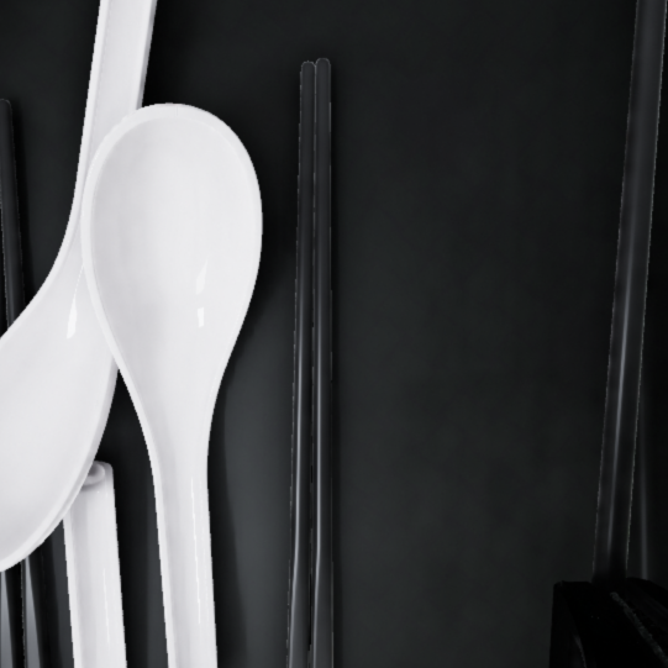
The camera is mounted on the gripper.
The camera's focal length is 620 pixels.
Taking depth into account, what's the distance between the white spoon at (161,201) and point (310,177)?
0.036 m
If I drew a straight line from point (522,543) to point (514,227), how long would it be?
0.084 m
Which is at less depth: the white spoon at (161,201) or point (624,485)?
point (624,485)
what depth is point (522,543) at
0.168 m
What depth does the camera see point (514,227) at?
0.157 m
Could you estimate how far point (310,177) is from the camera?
0.152 m
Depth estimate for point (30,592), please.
0.169 m
